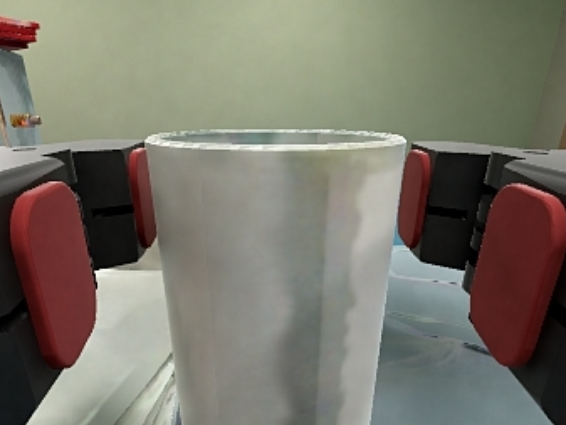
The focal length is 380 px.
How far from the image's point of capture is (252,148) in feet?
0.308

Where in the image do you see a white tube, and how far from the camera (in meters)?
(254,242), 0.099 meters

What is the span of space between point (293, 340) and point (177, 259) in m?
0.041

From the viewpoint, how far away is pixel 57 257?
0.070 m

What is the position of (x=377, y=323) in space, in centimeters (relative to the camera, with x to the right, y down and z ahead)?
(3.1, 4.0, 12.4)

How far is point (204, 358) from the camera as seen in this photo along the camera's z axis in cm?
11.3

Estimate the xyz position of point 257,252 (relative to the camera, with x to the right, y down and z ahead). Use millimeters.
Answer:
(-7, 13, 99)

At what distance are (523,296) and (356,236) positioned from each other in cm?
4.4

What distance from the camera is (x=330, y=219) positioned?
10.0cm

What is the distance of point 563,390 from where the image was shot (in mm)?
60

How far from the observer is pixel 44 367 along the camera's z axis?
6.4 centimetres

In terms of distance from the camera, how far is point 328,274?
4.07 inches

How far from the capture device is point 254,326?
10.4cm

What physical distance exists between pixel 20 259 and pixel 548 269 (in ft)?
0.282

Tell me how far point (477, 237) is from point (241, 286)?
0.230ft
